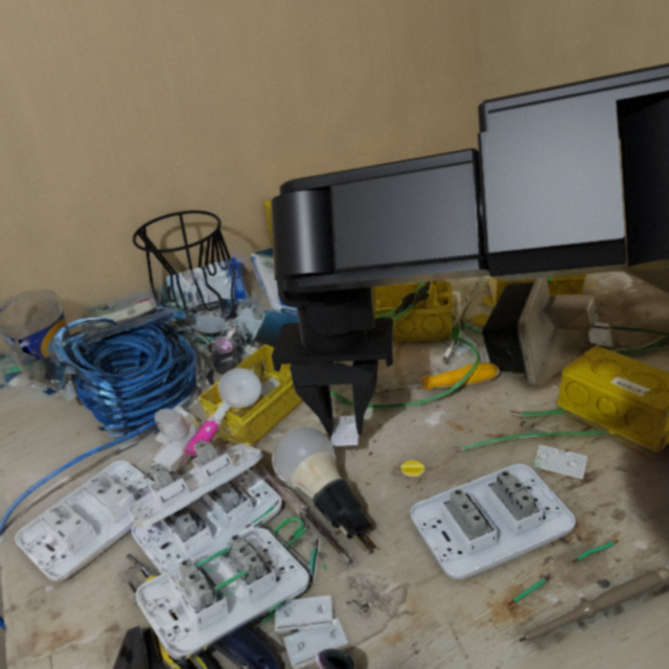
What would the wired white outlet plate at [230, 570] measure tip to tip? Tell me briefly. Probably 11.7 centimeters.
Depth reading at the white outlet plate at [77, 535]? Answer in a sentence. The depth is 56.7 centimeters.
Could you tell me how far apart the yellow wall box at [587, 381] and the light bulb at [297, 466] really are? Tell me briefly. Looks like 27.8 centimeters.
